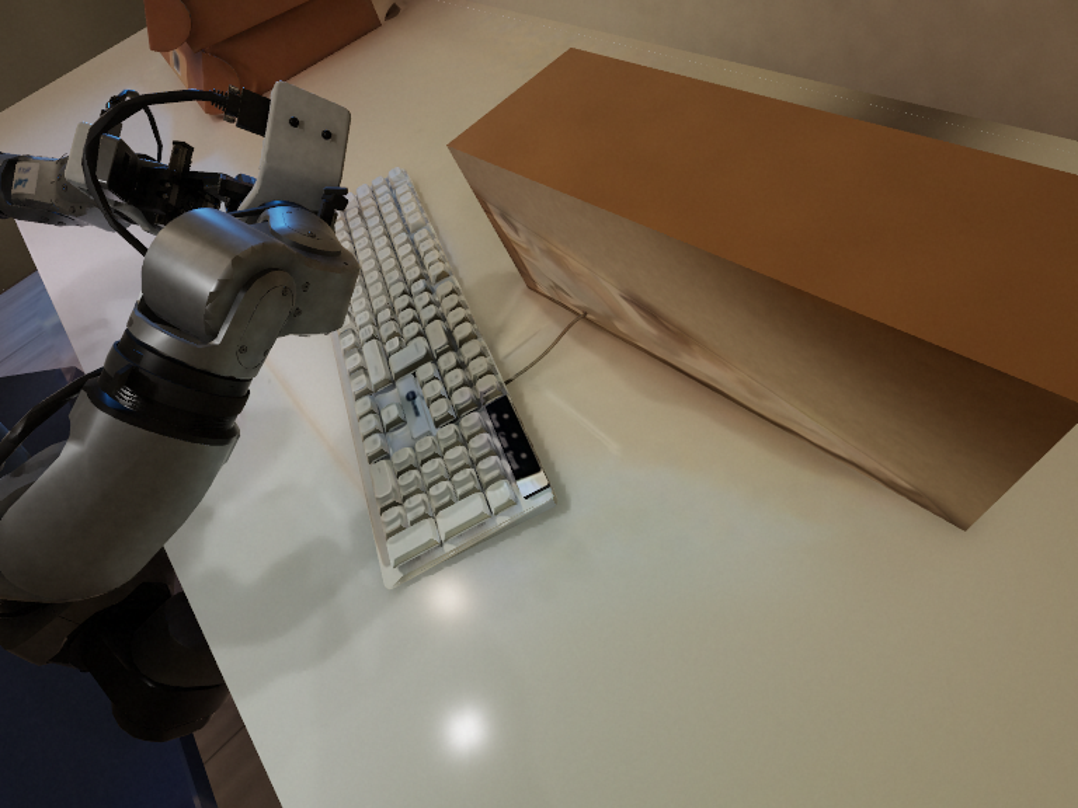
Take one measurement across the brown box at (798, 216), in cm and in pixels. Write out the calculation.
True size ≈ 17.3 cm
Opposite edges: (704, 387), (853, 119)
Size in pixels = √((853 − 704)² + (387 − 119)²) = 307 px
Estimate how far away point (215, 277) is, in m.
0.25
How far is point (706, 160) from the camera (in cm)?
30.5
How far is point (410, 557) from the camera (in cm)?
37.2
